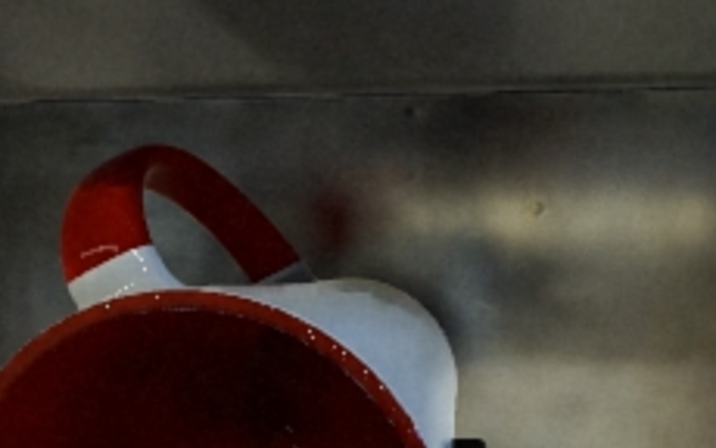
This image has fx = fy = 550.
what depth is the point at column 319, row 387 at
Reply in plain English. In this image, the depth of the point at column 319, row 387 is roughly 19.3 cm.
